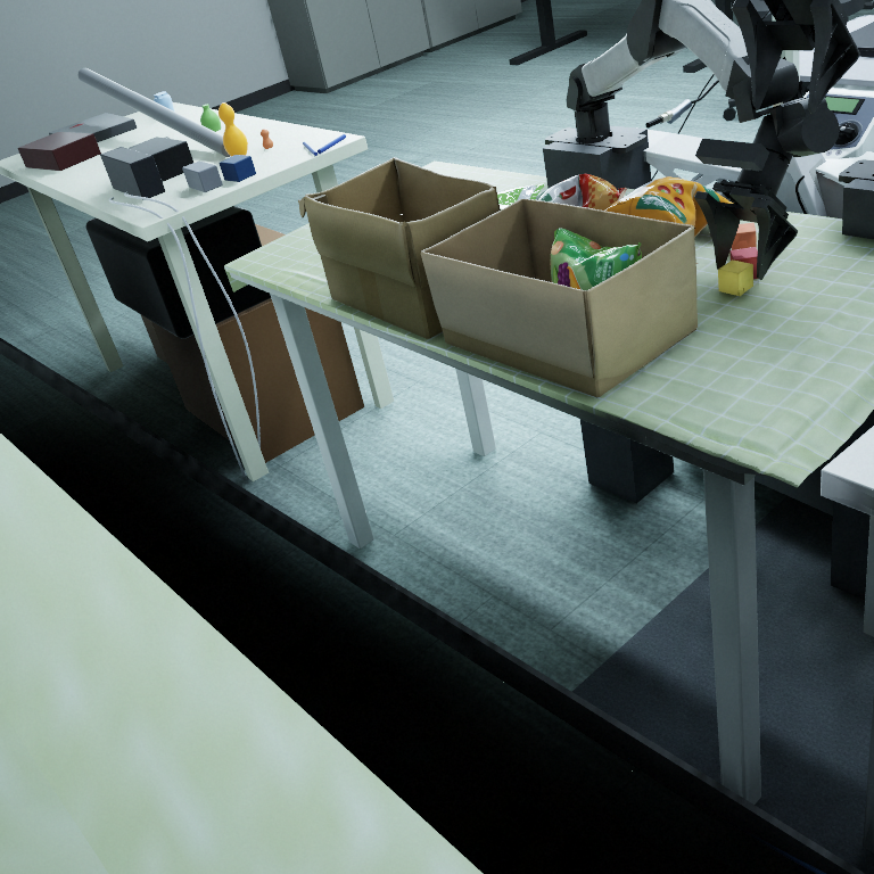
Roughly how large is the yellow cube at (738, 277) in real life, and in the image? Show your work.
Real size ≈ 4.8 cm
Edges: (718, 277), (753, 277)
Apparent size = 753 - 718 = 35 px
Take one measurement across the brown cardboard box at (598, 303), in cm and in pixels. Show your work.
Real size ≈ 37.1 cm
Edges: (426, 275), (697, 320)
Apparent size = sqrt((697 - 426)^2 + (320 - 275)^2) = 275 px
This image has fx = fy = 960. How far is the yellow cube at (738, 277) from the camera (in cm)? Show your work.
Distance from the camera = focal length * real size / apparent size = 960 * 4.8 / 35 = 131.7 cm
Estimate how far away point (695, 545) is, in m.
2.005
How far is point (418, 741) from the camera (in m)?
1.722
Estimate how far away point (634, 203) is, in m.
1.459
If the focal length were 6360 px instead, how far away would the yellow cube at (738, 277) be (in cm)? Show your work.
Distance from the camera = focal length * real size / apparent size = 6360 * 4.8 / 35 = 872.2 cm
